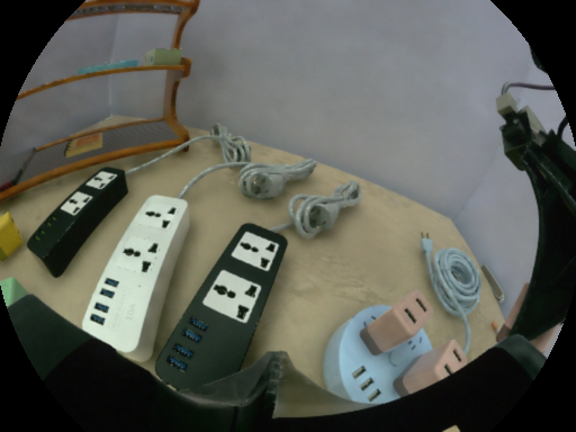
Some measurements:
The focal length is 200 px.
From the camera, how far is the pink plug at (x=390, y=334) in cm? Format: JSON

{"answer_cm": 10.9}

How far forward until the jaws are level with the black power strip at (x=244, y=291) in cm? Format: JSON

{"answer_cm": 4.8}

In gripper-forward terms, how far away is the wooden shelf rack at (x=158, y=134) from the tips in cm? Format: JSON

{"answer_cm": 28.3}

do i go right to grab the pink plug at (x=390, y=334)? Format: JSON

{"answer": true}

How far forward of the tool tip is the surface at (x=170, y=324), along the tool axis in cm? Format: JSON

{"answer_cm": 2.7}

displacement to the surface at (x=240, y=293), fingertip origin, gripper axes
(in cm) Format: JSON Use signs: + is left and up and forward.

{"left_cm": 2.9, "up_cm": 0.3, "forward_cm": 4.7}

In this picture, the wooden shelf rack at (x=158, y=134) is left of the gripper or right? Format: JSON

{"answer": "left"}

